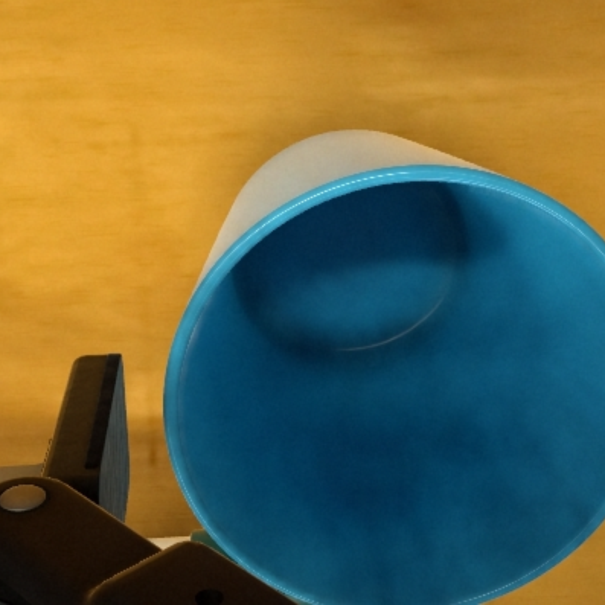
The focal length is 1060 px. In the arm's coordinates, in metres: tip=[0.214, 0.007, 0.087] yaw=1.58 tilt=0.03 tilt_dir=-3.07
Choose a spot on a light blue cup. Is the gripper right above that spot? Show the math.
Light blue cup: pixel (340, 299)
Going straight down, the gripper lands at: (346, 239)
Offset right in the picture ≈ -0.001 m
Offset up in the picture ≈ -0.014 m
Picture right, in the arm's axes = (cos(yaw), sin(yaw)) = (cos(1.58), sin(1.58)) = (-0.009, 1.000)
Picture up, in the arm's axes = (-sin(yaw), cos(yaw)) = (-1.000, -0.009)
Move = offset right × picture right + offset up × picture up = -0.001 × (-0.009, 1.000) + (-0.014) × (-1.000, -0.009) = (0.014, -0.001) m
Target = tip + move = (0.214, 0.007) + (0.014, -0.001) = (0.228, 0.006) m
Length of the move = √(0.014² + (-0.001)²) = 0.014 m
Lined up (within 0.02 m)? 0.014 < 0.02, so yes
